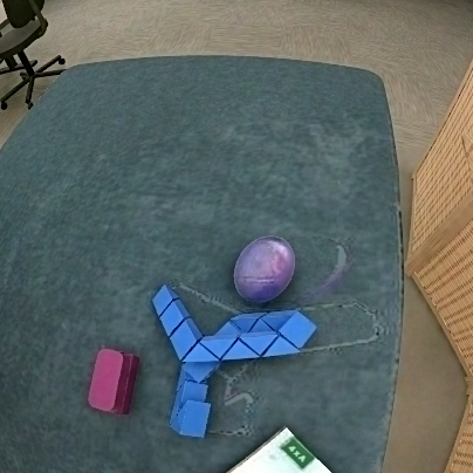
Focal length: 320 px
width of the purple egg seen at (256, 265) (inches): 3
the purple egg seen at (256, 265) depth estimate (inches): 12
